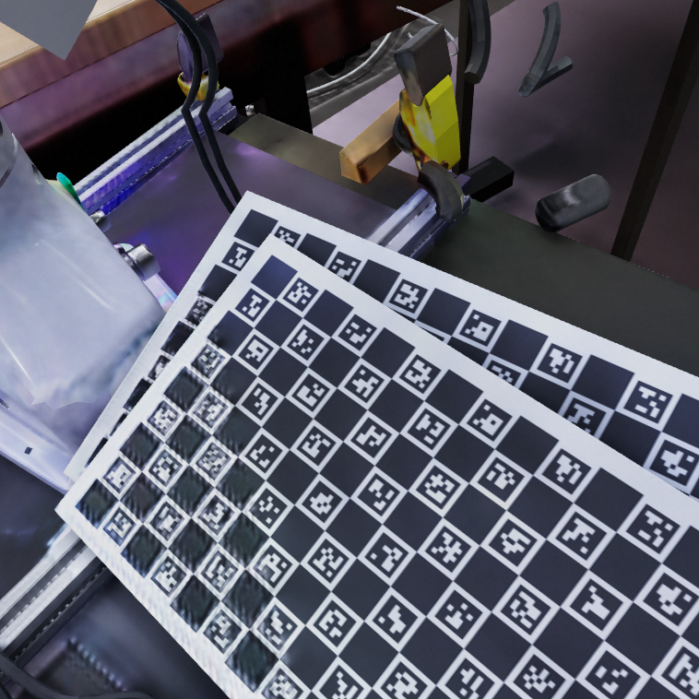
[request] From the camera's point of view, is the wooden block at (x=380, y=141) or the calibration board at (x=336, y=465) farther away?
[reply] The wooden block
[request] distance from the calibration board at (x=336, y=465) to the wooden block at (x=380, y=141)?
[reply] About 26 centimeters
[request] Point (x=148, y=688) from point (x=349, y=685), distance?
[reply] About 11 centimeters
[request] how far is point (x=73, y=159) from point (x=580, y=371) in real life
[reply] About 52 centimeters
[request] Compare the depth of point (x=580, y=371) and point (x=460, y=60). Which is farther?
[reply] Point (x=460, y=60)
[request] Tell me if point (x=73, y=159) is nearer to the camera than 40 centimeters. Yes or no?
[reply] No
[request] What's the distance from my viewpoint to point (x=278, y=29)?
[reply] About 68 centimeters
